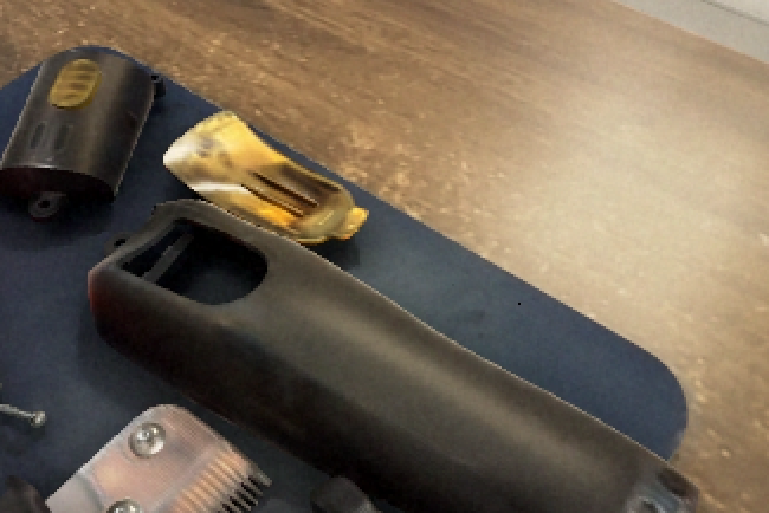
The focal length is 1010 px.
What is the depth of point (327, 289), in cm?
23.0
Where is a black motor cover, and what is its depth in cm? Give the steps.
Location: (95, 95)
Edge pixels: (21, 114), (128, 160)
Size in the image = √((128 - 21)² + (160 - 114)²) = 116 px
Actual size ≈ 3.3 cm
Distance from the camera = focal length · actual size / size in the image = 1010 · 3.3 / 116 = 28.7 cm
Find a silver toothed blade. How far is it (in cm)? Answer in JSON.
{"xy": [169, 481], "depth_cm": 21.8}
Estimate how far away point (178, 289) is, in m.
0.257
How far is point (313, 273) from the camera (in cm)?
23.5
